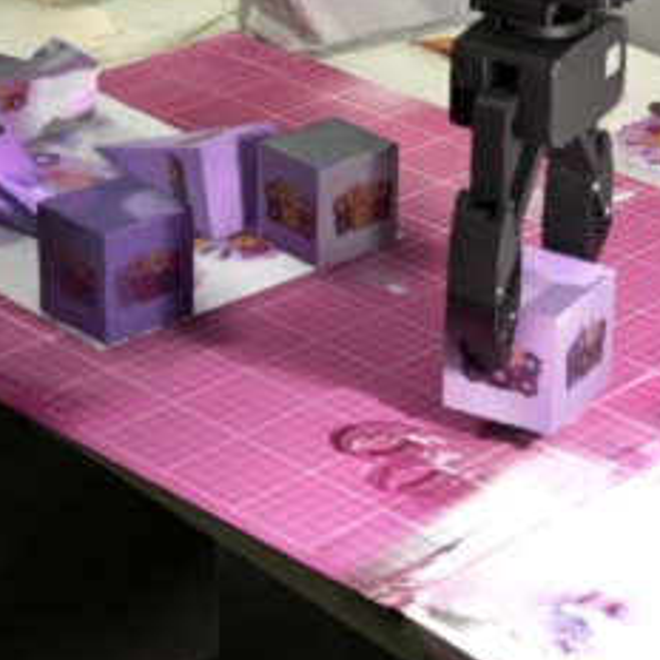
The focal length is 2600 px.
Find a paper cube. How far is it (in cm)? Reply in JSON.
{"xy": [556, 385], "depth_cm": 124.8}
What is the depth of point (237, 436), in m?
1.278
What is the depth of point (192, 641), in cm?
237.4
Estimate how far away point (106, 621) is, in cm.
229.0
